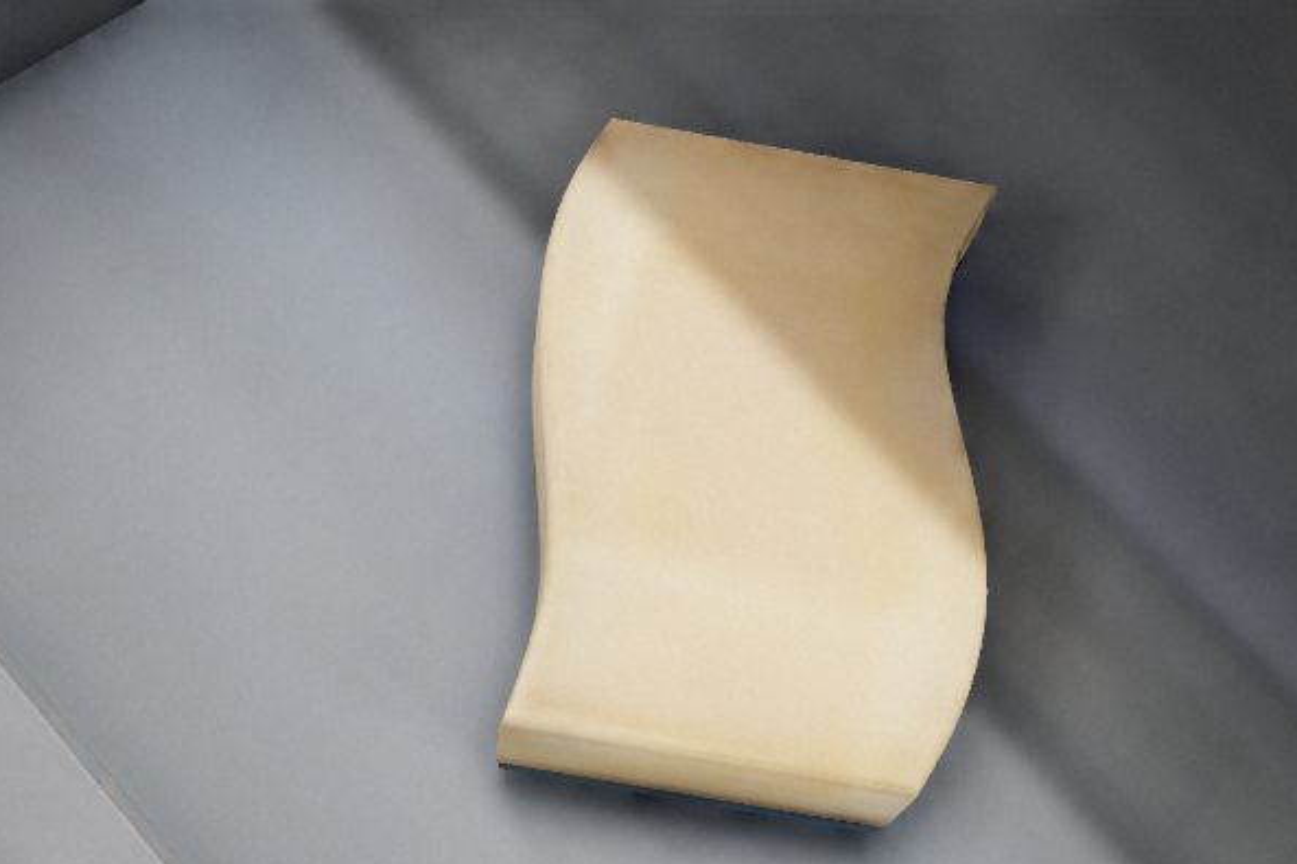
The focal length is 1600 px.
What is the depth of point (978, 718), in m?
0.284
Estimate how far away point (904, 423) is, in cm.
27.0
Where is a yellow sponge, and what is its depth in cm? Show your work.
Position in the image: (773, 416)
Edge pixels: (729, 809), (791, 151)
Apparent size = √((791 - 729)² + (809 - 151)²) = 661 px
Real size ≈ 11.7 cm
Distance = focal length × real size / apparent size = 1600 × 11.7 / 661 = 28.3 cm
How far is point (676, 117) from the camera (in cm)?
31.8
